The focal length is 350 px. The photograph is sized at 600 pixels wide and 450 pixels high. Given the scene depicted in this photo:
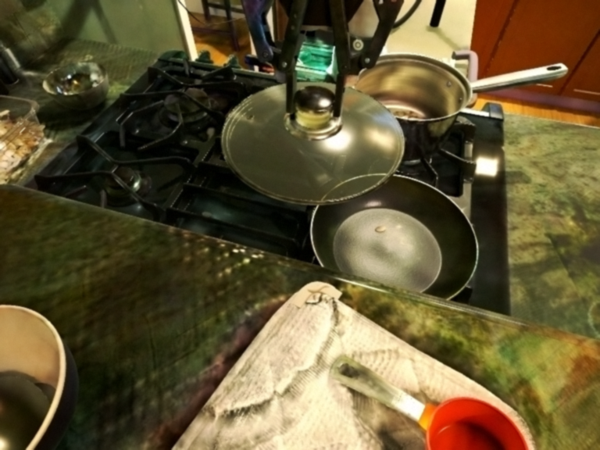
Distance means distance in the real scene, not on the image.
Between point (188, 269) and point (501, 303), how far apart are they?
41.5 centimetres

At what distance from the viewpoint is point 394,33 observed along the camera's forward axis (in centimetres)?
123.6

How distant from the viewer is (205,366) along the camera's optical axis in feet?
0.888

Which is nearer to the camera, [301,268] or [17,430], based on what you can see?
[17,430]

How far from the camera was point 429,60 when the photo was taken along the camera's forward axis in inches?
23.07

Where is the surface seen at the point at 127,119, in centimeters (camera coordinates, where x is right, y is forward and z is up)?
(-31.2, 63.9, 19.2)

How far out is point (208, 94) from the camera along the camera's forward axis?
0.777m

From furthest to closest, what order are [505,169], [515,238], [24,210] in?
[505,169], [515,238], [24,210]

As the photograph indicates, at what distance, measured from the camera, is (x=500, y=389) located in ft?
0.858

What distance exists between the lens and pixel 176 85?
2.615 ft

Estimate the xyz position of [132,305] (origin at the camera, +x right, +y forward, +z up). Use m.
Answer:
(-0.143, 0.301, -0.068)

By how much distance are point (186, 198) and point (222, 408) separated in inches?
14.88

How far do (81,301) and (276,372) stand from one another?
18.1cm

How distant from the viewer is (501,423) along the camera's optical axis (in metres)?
0.211

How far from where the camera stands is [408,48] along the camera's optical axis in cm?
117.4

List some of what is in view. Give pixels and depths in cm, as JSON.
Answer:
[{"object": "orange cup", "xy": [482, 426], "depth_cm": 22.9}, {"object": "glass pot lid", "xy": [316, 159], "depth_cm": 33.3}, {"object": "grate", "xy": [177, 141], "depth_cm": 62.9}, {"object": "shiny bowl", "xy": [61, 82], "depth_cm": 74.7}]

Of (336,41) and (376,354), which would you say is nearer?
(376,354)

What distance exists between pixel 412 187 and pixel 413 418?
33.6 cm
